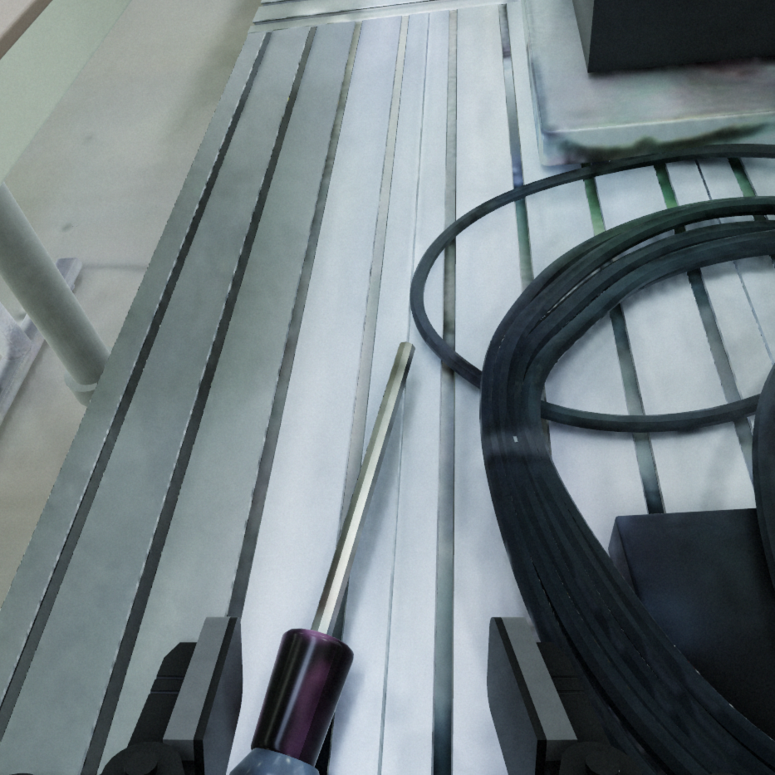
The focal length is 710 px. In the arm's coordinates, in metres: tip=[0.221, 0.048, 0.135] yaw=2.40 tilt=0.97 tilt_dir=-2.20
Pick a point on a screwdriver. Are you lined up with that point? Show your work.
Screwdriver: at (316, 656)
Going straight down, the gripper lands at: (387, 715)
Error right in the picture ≈ -0.014 m
Error up in the picture ≈ 0.008 m
Picture right, in the arm's axes = (cos(yaw), sin(yaw)) = (cos(2.40), sin(2.40)) = (-0.737, 0.675)
Picture up, in the arm's axes = (-sin(yaw), cos(yaw)) = (-0.675, -0.737)
Move = error right · picture right + error up · picture up = -0.014 · (-0.737, 0.675) + 0.008 · (-0.675, -0.737) = (0.005, -0.015) m
Target = tip + move = (0.221, 0.048) + (0.005, -0.015) = (0.226, 0.033) m
Length of the move = √(0.005² + (-0.015)²) = 0.016 m
Lined up (within 0.02 m)? 0.016 < 0.02, so yes
